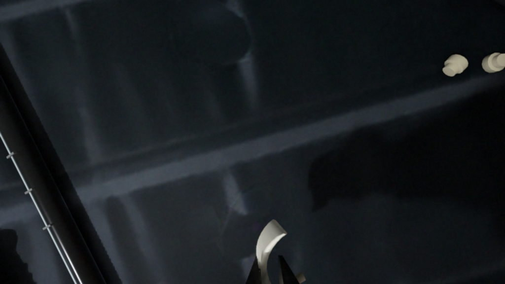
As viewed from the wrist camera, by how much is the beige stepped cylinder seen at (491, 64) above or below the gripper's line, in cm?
8.2 centimetres up.

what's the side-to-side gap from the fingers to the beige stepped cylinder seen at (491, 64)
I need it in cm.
14.6 centimetres to the right.

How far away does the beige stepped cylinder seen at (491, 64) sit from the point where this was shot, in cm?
18.4 centimetres.

